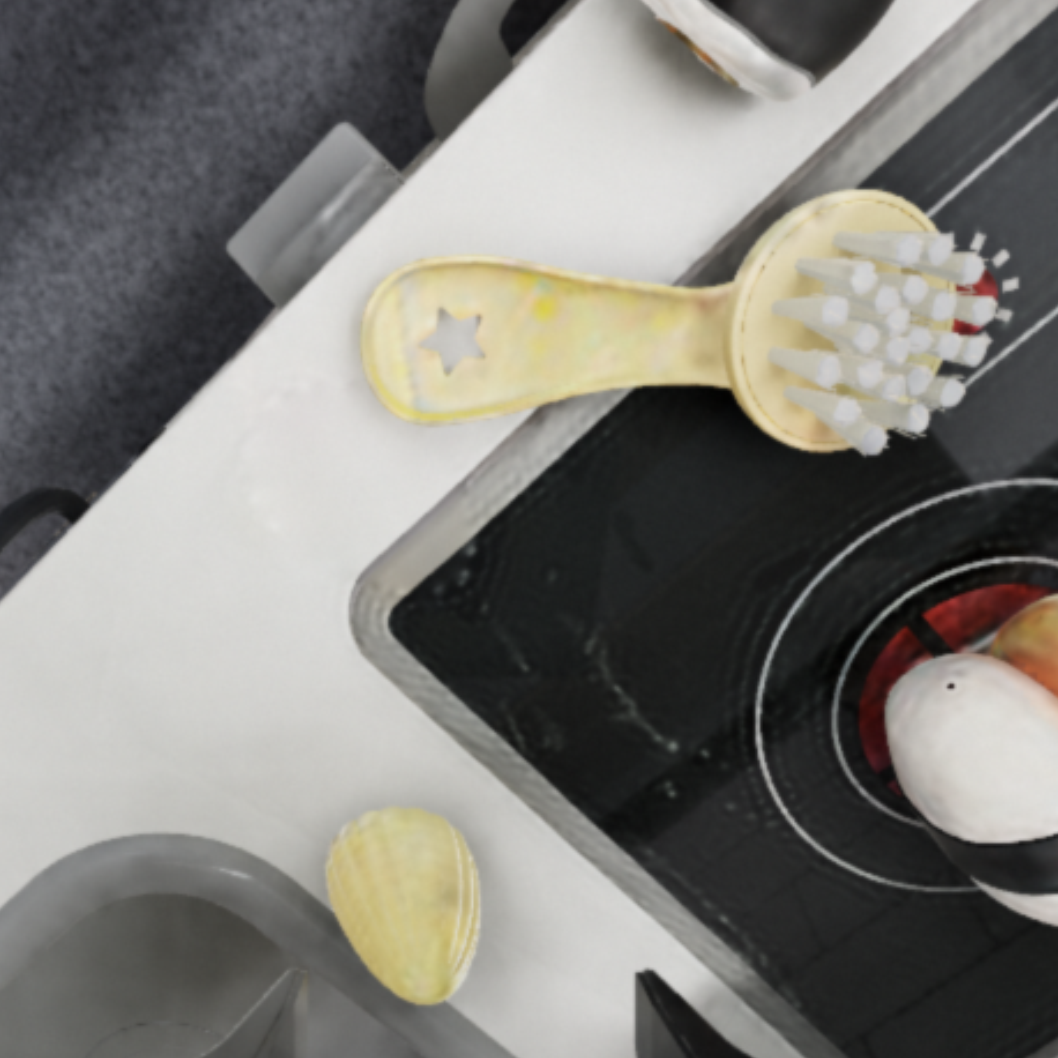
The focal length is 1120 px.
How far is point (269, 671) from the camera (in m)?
0.216
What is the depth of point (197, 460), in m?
0.200
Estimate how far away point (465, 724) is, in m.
0.216
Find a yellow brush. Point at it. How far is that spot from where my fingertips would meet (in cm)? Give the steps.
Where the fingertips would meet: at (471, 1009), depth ≈ 16.6 cm
Yellow brush: at (835, 315), depth ≈ 15.5 cm
Forward = object depth − fingertip depth = 15.5 − 16.6 = -1.1 cm
Right of the fingertips ≈ 5.1 cm
Down from the fingertips ≈ -10.1 cm
Straight-line distance = √(forward² + right² + down²) = √((-1.1)² + 5.1² + (-10.1)²) = 11.4 cm
